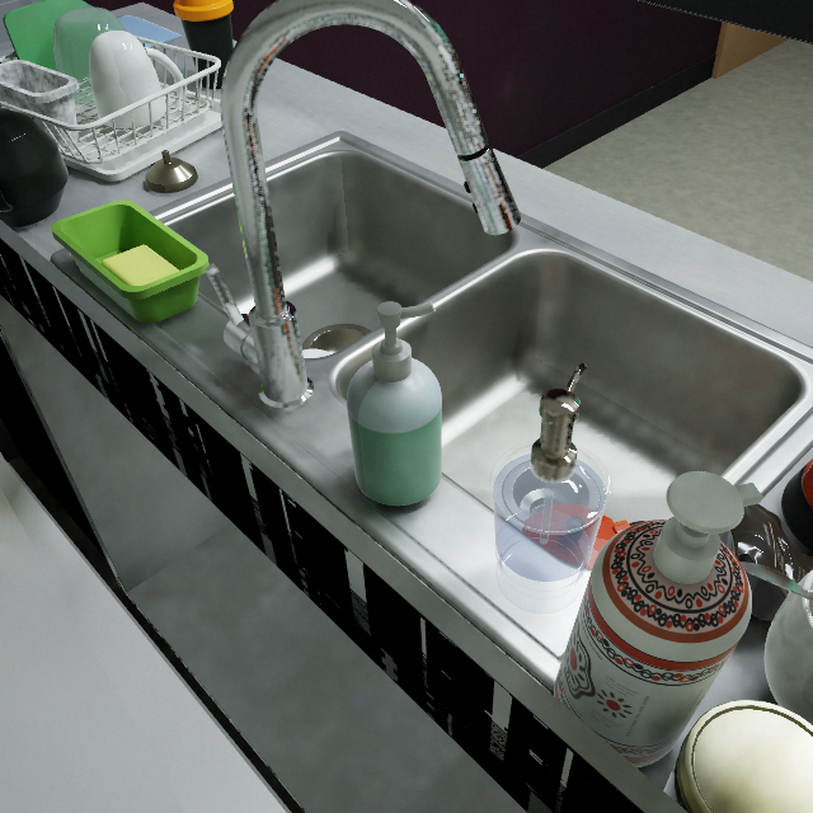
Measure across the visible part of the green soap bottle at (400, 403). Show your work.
Real span: about 7.6 cm
Opposite edges: (347, 403), (441, 403)
Span in pixels = 441 - 347 = 94 px
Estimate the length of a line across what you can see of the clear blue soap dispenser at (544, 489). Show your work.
Real span: about 8.4 cm
Opposite edges: (491, 493), (612, 485)
Span in pixels = sqrt((612 - 491)^2 + (493 - 485)^2) = 121 px
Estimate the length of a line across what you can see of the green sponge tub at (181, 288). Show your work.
Real span: about 10.6 cm
Opposite edges: (101, 289), (160, 221)
Span in pixels = sqrt((160 - 101)^2 + (289 - 221)^2) = 90 px
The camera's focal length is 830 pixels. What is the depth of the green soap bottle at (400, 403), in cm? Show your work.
Distance from the camera = focal length * real span / span in pixels = 830 * 7.6 / 94 = 67.1 cm
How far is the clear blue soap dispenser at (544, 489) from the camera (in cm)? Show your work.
Distance from the camera = focal length * real span / span in pixels = 830 * 8.4 / 121 = 57.6 cm
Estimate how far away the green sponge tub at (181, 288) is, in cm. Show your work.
Distance from the camera = focal length * real span / span in pixels = 830 * 10.6 / 90 = 97.8 cm
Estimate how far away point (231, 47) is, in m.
1.378
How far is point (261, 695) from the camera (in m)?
1.443
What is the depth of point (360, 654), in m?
1.493
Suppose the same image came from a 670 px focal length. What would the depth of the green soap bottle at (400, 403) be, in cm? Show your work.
Distance from the camera = focal length * real span / span in pixels = 670 * 7.6 / 94 = 54.2 cm
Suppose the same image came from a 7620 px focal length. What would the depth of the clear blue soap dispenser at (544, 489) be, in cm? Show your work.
Distance from the camera = focal length * real span / span in pixels = 7620 * 8.4 / 121 = 529.0 cm
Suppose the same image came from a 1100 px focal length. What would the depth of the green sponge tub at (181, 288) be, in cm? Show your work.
Distance from the camera = focal length * real span / span in pixels = 1100 * 10.6 / 90 = 129.6 cm
